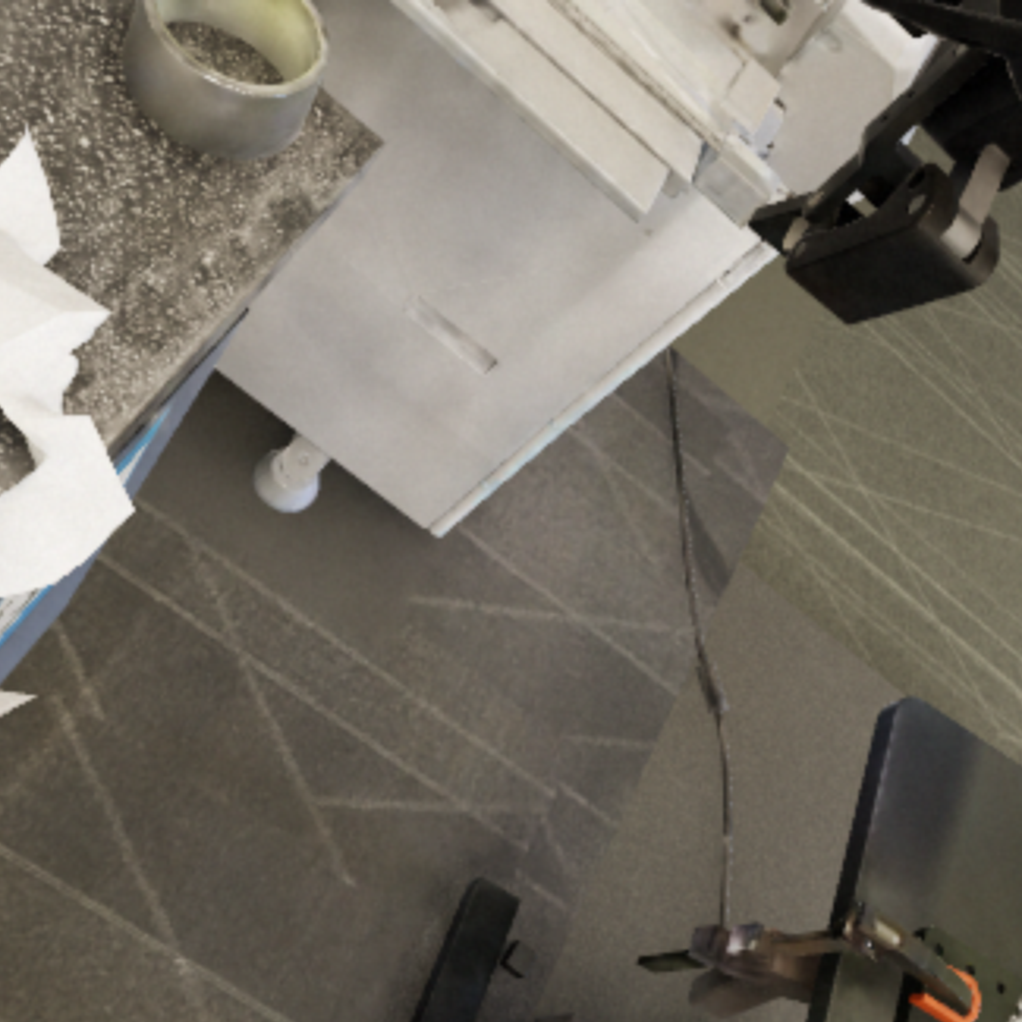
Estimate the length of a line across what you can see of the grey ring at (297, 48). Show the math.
Physical span ≈ 8.9 cm
Edge pixels: (126, 80), (320, 80)
Apparent span = 320 - 126 = 194 px
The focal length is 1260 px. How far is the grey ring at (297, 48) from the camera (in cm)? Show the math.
Depth = focal length · physical span / apparent span = 1260 · 8.9 / 194 = 57.8 cm
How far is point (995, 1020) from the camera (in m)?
0.733
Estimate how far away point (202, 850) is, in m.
1.332
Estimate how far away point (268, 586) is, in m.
1.471
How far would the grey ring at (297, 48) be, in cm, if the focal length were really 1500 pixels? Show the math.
Depth = focal length · physical span / apparent span = 1500 · 8.9 / 194 = 68.8 cm
